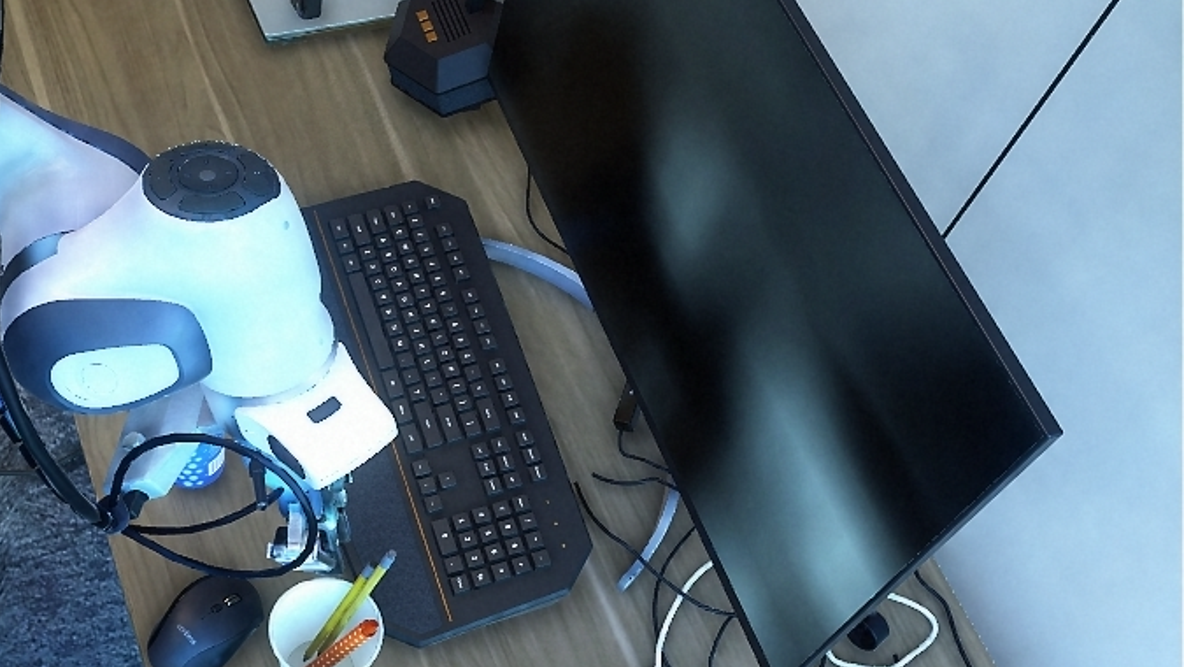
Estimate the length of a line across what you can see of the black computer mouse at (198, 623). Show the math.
Actual size ≈ 6.7 cm
Endpoints: (173, 601), (234, 654)
Size in the image = sqrt((234 - 173)^2 + (654 - 601)^2) = 81 px
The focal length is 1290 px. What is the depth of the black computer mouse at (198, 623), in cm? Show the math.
Distance = focal length * actual size / size in the image = 1290 * 6.7 / 81 = 106.7 cm
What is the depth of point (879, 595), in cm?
89.6
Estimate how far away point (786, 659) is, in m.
1.033
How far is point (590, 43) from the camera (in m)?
1.122
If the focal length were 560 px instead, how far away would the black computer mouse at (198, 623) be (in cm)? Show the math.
Distance = focal length * actual size / size in the image = 560 * 6.7 / 81 = 46.3 cm
